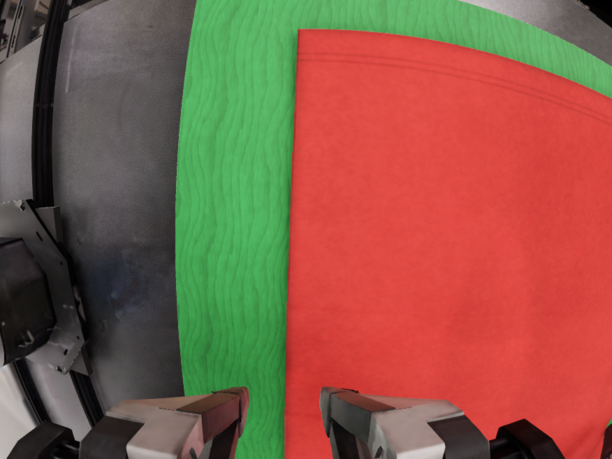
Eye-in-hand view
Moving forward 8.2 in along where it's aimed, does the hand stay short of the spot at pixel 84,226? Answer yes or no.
no

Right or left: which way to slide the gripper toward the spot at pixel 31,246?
left

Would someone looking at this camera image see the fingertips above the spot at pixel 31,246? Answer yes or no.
no

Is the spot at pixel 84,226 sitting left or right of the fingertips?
left

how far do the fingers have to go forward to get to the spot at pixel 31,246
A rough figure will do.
10 cm

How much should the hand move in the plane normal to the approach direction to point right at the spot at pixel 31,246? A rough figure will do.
left 26 cm, then up 7 cm

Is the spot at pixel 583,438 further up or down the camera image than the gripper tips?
down

